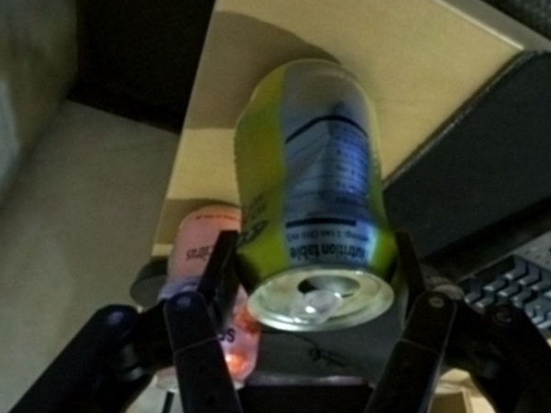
Wider than 1.6 inches? I mean the yellow can at (308, 168). Answer: Yes
Whats the length of the yellow can at (308, 168)
No need to be exact. Answer: 5 inches
